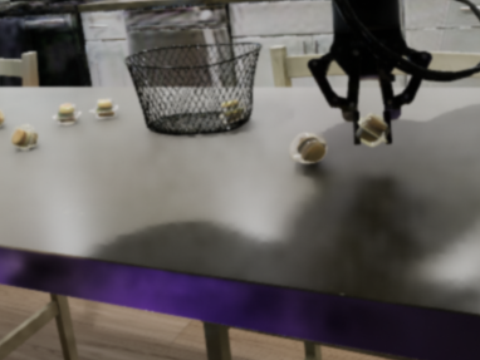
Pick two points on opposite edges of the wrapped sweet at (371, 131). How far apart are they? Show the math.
Actual size ≈ 3.6 cm
Edges: (370, 146), (374, 114)
Size in the image = √((374 - 370)² + (146 - 114)²) = 32 px
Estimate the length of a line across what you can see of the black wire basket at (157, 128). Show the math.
Actual size ≈ 16.6 cm
Edges: (137, 92), (253, 86)
Size in the image = √((253 - 137)² + (92 - 86)²) = 116 px
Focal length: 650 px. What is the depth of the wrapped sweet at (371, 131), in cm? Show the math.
Distance from the camera = focal length × actual size / size in the image = 650 × 3.6 / 32 = 73.1 cm
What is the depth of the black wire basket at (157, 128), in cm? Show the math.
Distance from the camera = focal length × actual size / size in the image = 650 × 16.6 / 116 = 93.0 cm
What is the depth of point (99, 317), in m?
2.18
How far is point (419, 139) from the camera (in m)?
0.79
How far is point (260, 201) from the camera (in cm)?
65.1
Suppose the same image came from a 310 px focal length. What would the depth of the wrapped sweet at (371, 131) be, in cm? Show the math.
Distance from the camera = focal length × actual size / size in the image = 310 × 3.6 / 32 = 34.9 cm
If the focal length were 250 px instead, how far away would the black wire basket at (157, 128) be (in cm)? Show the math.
Distance from the camera = focal length × actual size / size in the image = 250 × 16.6 / 116 = 35.8 cm
